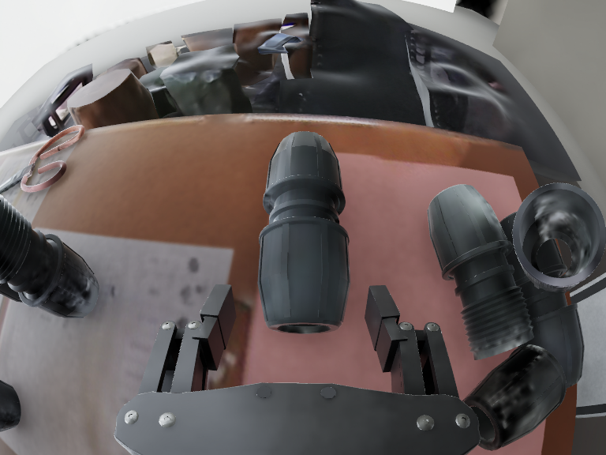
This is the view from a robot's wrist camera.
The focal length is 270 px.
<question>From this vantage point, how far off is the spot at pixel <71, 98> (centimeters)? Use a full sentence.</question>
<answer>The range from the camera to the spot at pixel <71, 98> is 92.6 cm.</answer>
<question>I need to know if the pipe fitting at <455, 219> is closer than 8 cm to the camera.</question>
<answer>No.</answer>
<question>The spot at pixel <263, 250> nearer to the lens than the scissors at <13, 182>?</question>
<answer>Yes.</answer>
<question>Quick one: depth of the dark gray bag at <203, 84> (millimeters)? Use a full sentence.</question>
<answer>The dark gray bag at <203, 84> appears at a camera distance of 921 mm.</answer>
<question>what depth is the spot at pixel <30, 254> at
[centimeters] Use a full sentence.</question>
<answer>The distance from the camera to the spot at pixel <30, 254> is 8.7 cm.</answer>
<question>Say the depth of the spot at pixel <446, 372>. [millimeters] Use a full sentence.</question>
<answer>Looking through the camera, the spot at pixel <446, 372> is about 65 mm away.</answer>
